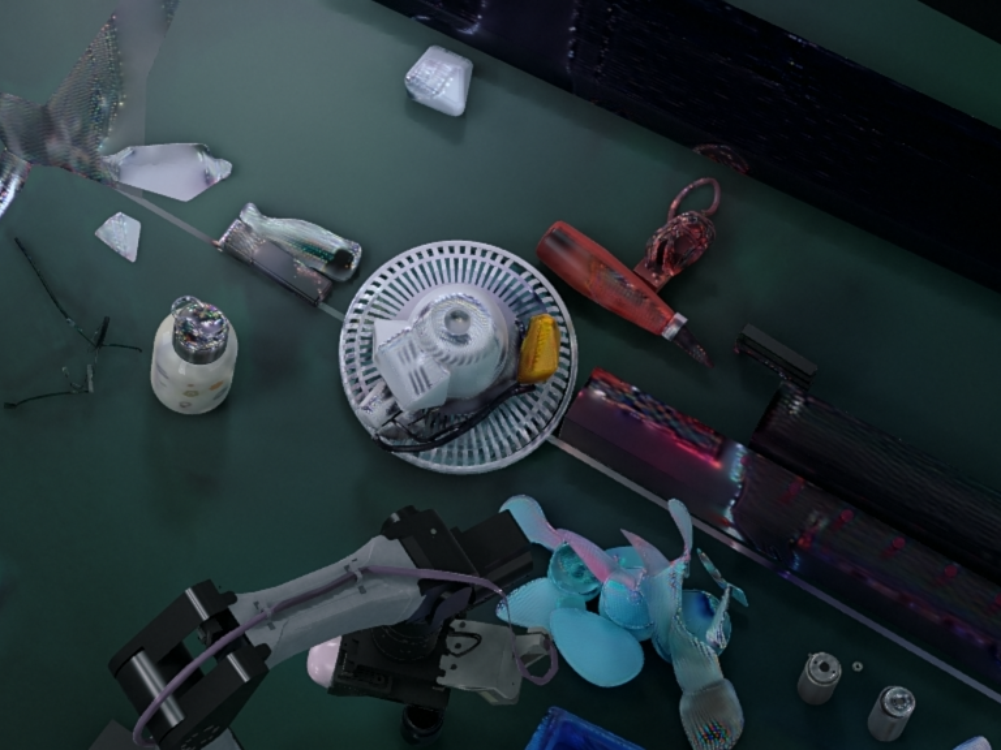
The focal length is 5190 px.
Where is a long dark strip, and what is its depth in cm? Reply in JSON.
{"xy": [954, 602], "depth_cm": 462.4}
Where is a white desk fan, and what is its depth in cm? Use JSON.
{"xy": [432, 373], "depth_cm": 457.6}
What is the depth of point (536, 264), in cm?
478.0
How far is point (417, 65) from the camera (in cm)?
481.6
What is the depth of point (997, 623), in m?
4.619
